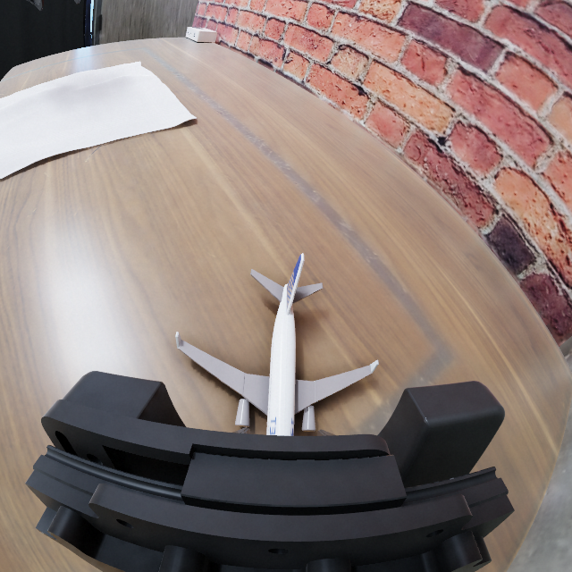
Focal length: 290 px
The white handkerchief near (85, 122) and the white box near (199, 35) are 742 mm apart.
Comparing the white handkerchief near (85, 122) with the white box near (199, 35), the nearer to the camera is the white handkerchief.
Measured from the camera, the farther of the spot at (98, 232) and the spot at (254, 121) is the spot at (254, 121).
